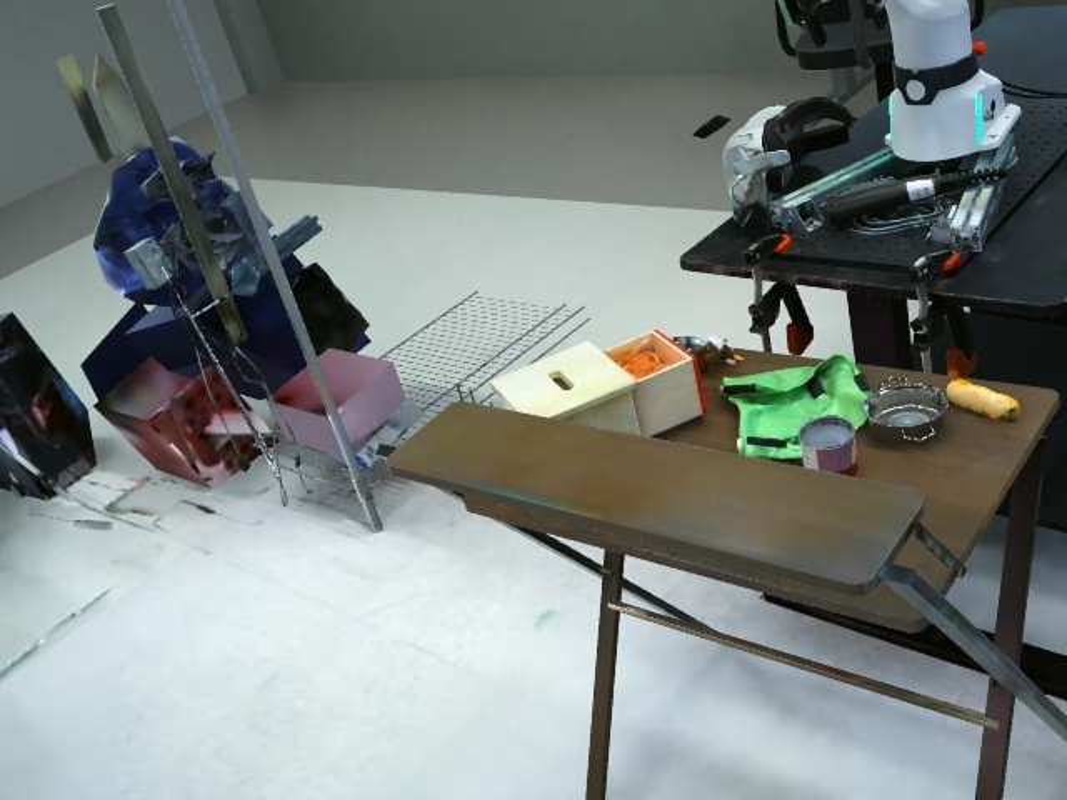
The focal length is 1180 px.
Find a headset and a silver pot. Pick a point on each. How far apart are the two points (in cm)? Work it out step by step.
Headset: at (756, 147), depth ≈ 181.6 cm
Silver pot: at (906, 409), depth ≈ 148.6 cm
Offset in the image plane ≈ 42.2 cm
Depth offset = 181.6 − 148.6 = 33.0 cm
Straight-line distance = √(offset in the image plane² + depth offset²) = √(42.2² + 33.0²) = 53.6 cm
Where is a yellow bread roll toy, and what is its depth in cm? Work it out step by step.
Position in the image: (967, 394)
Edges: (946, 386), (1018, 414)
Apparent size = √((1018 − 946)² + (414 − 386)²) = 77 px
True size ≈ 9.8 cm
Distance = focal length × true size / apparent size = 1180 × 9.8 / 77 = 150.2 cm
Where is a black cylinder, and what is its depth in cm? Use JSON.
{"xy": [877, 200], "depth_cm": 175.9}
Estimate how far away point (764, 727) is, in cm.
202.5
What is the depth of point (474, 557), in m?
2.660
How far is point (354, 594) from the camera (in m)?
2.652
